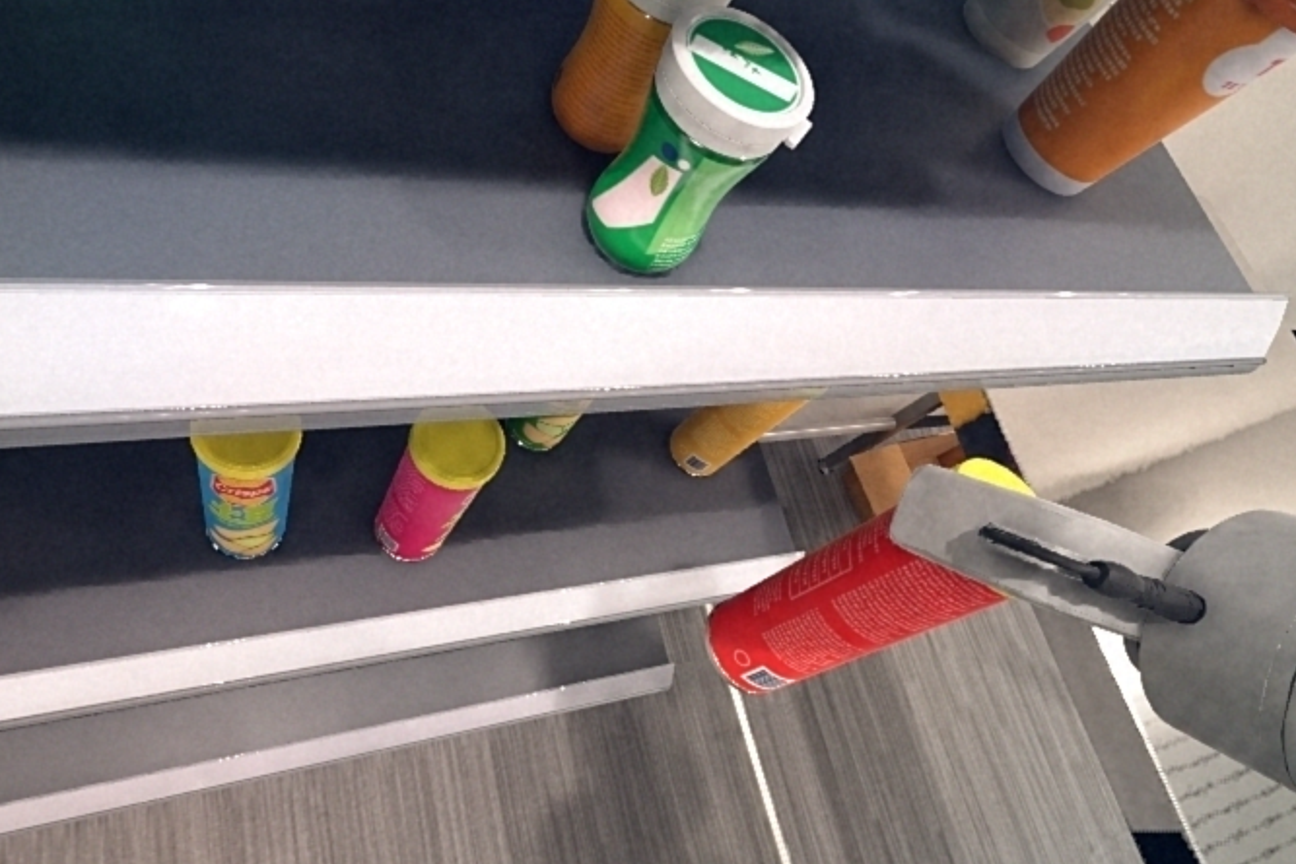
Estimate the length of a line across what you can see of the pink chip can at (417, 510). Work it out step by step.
True span: about 6.2 cm
Edges: (386, 494), (450, 527)
Span in the image = sqrt((450 - 386)^2 + (527 - 494)^2) = 72 px
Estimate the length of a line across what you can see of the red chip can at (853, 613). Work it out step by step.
True span: about 6.7 cm
Edges: (826, 543), (869, 654)
Span in the image = sqrt((869 - 826)^2 + (654 - 543)^2) = 119 px
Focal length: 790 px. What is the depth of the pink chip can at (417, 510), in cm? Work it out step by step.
Depth = focal length * true span / span in the image = 790 * 6.2 / 72 = 68.0 cm
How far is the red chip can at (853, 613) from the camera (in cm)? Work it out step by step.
Depth = focal length * true span / span in the image = 790 * 6.7 / 119 = 44.5 cm
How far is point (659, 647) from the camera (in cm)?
123.4
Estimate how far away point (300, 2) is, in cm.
32.1
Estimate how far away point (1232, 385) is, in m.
0.904
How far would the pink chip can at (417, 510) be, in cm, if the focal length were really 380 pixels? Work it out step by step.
Depth = focal length * true span / span in the image = 380 * 6.2 / 72 = 32.7 cm
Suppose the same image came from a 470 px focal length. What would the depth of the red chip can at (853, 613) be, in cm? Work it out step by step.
Depth = focal length * true span / span in the image = 470 * 6.7 / 119 = 26.5 cm
